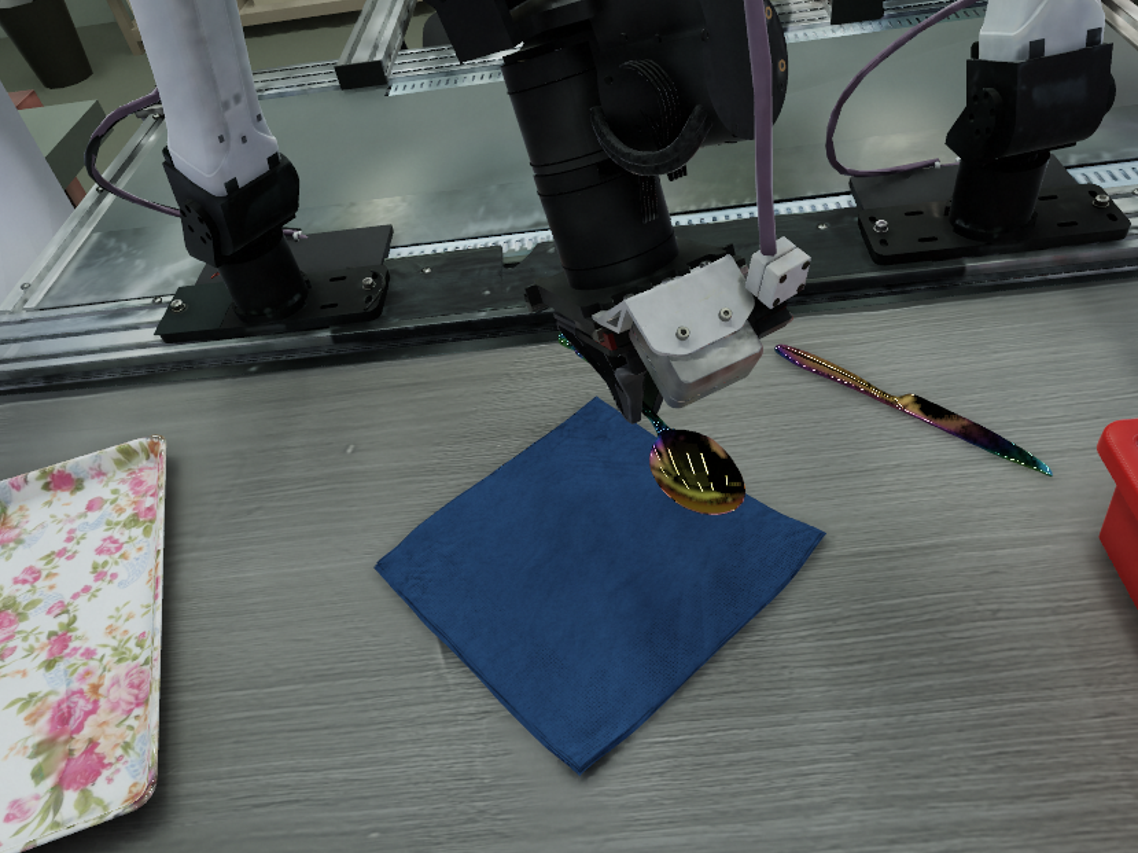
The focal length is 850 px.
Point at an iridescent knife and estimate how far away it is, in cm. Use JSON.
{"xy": [964, 431], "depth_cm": 55.3}
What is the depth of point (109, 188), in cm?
71.1
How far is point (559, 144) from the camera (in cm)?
36.9
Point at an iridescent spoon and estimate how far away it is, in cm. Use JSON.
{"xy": [687, 460], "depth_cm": 47.1}
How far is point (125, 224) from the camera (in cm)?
90.5
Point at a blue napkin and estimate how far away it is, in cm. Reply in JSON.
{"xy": [514, 580], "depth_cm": 51.7}
